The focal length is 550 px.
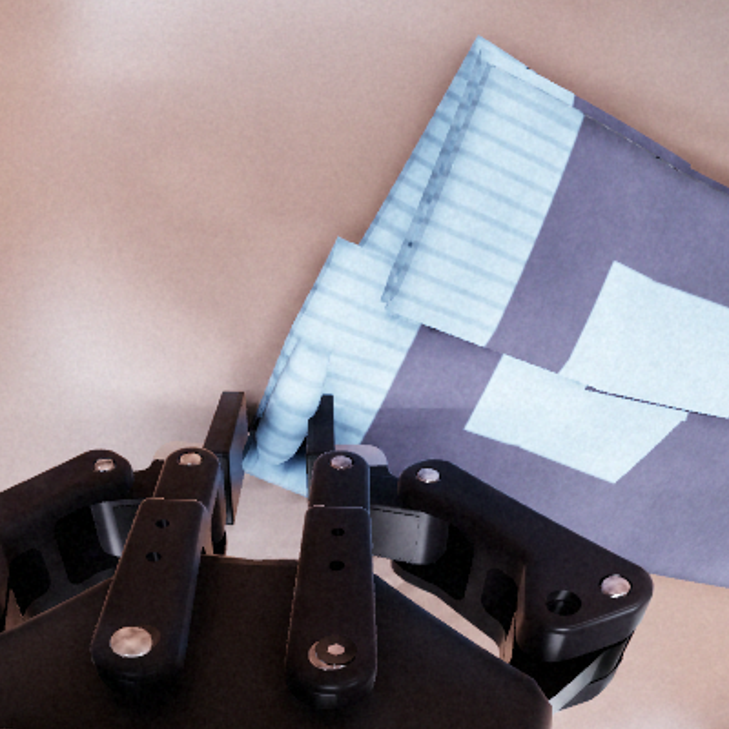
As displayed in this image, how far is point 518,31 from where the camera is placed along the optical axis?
138 millimetres

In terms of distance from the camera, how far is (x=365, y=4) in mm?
131

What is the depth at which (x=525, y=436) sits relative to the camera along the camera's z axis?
0.177 m

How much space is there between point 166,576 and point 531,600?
0.055 m

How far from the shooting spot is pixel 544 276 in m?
0.152

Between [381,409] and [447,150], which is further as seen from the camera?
[381,409]

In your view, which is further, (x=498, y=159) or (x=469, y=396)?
(x=469, y=396)

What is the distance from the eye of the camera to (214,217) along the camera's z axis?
0.150m

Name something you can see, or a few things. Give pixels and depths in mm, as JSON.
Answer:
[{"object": "shorts", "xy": [611, 283], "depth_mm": 155}]

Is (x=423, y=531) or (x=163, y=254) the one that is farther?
(x=163, y=254)

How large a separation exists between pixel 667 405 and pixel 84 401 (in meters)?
0.200

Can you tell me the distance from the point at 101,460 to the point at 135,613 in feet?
0.168

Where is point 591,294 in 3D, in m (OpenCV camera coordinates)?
(0.069, -0.019, 0.156)

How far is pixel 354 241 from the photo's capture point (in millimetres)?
157

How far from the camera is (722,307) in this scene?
0.530 ft

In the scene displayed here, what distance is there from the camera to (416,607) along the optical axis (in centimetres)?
8.3

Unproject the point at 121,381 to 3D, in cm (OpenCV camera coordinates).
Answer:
(-7.8, 0.8, 16.6)

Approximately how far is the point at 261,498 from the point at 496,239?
0.116m
